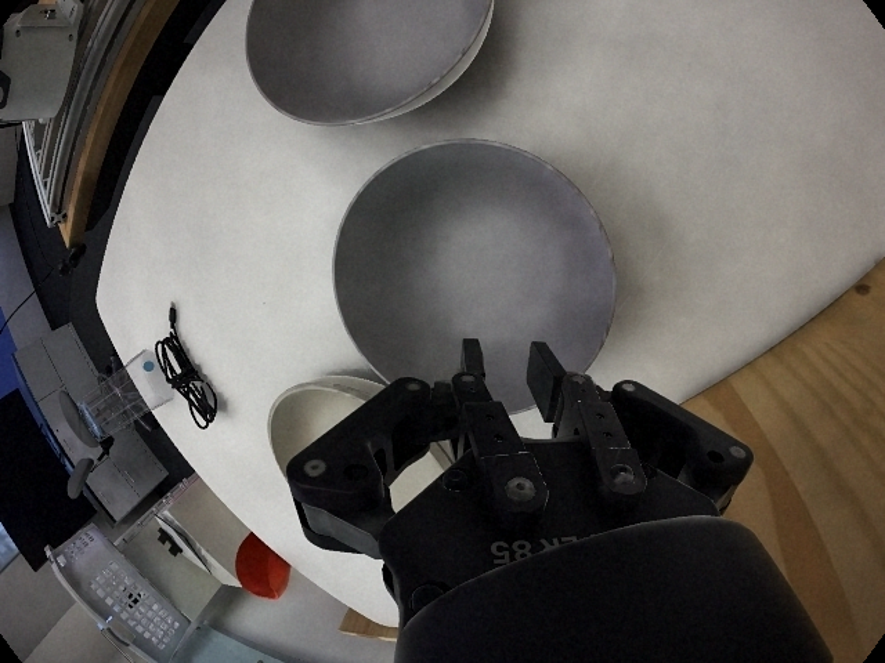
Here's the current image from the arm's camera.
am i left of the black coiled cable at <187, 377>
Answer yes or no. No.
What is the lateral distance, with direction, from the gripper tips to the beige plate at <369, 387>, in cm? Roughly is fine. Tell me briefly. Best guess: 9 cm left.
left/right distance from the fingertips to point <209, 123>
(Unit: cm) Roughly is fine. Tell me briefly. Roughly 26 cm left.
